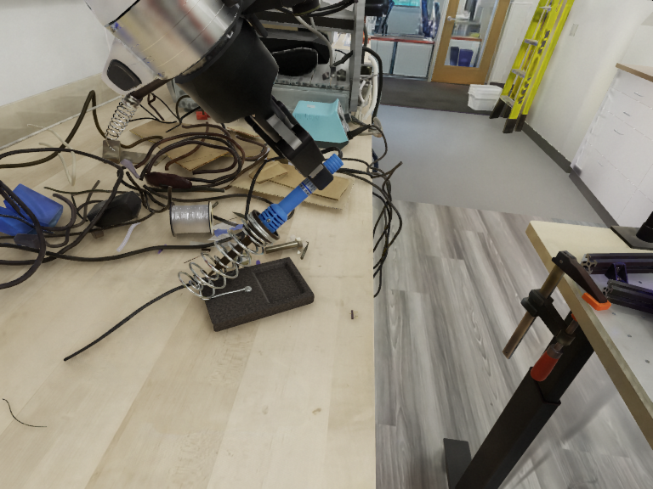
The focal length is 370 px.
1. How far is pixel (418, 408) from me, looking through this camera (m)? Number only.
1.372
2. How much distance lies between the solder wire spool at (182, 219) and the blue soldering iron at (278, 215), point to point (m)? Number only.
0.206
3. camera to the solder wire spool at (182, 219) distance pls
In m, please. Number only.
0.535
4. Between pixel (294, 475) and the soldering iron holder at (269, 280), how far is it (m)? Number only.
0.234
